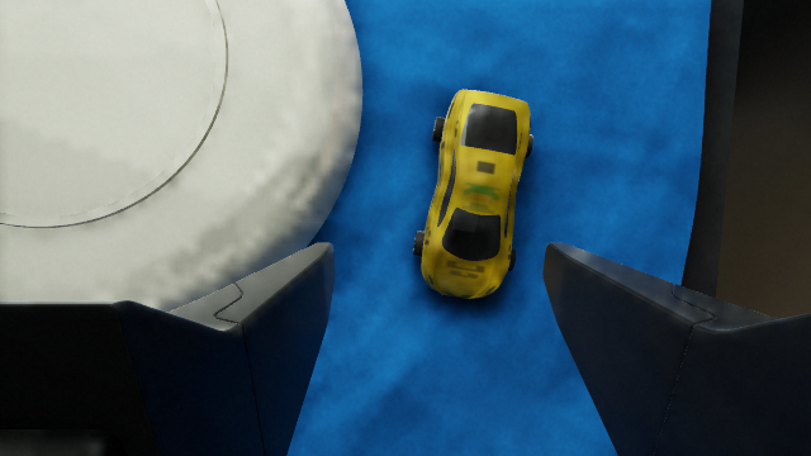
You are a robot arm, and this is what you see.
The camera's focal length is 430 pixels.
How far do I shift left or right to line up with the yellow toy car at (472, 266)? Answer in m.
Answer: right 0.015 m
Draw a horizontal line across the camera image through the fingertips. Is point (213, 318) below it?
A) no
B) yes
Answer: B
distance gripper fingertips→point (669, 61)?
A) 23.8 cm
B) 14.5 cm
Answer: B
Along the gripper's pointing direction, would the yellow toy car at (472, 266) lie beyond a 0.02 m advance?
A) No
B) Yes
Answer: B
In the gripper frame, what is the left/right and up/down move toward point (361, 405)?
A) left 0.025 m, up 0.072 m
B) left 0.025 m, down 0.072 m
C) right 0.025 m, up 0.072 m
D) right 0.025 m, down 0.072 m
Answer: B
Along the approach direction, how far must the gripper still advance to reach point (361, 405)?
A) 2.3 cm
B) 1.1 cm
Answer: A
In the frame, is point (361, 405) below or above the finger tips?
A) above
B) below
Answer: B
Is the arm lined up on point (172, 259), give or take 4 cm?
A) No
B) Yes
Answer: A
